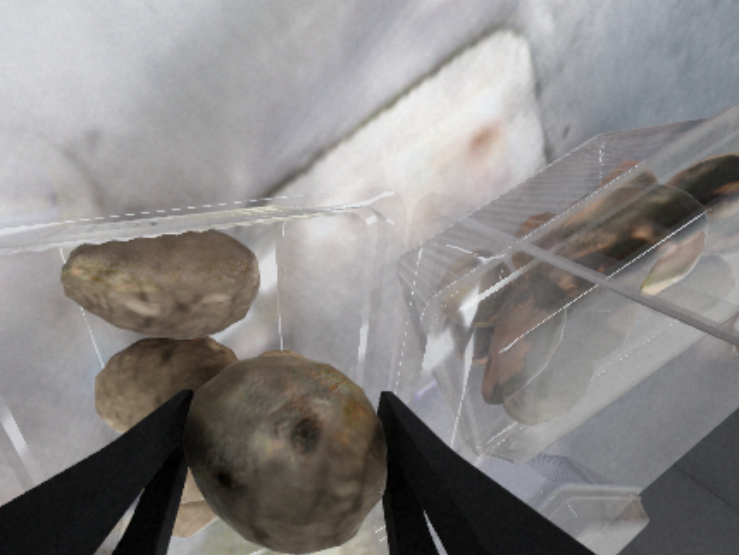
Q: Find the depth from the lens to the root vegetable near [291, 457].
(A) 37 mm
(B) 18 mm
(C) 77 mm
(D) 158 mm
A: C
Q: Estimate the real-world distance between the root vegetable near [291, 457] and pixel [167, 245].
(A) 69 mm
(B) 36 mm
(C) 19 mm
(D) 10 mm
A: A
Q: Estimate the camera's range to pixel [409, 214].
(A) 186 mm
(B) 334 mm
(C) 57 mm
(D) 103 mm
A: A
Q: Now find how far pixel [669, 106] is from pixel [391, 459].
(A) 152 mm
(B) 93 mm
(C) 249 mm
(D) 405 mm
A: C
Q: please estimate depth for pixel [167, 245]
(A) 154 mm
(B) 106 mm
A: B
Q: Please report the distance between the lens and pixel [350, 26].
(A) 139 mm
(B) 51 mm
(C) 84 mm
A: A
